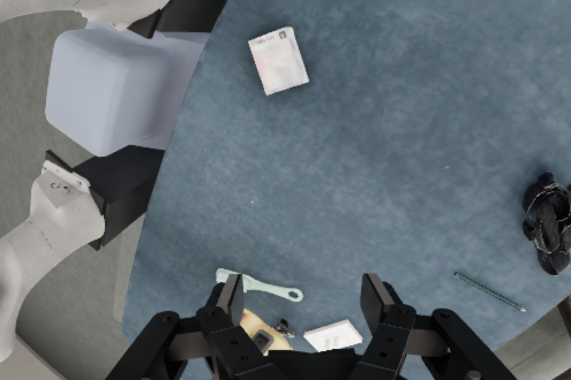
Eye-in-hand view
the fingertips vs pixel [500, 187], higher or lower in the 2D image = Lower.
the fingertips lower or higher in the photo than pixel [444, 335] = Higher.
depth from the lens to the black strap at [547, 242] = 36.7 centimeters.
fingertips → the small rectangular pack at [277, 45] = 29.4 centimeters.
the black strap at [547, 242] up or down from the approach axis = Down.
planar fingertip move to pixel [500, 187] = 27.9 centimeters to the right and 3.0 centimeters up.
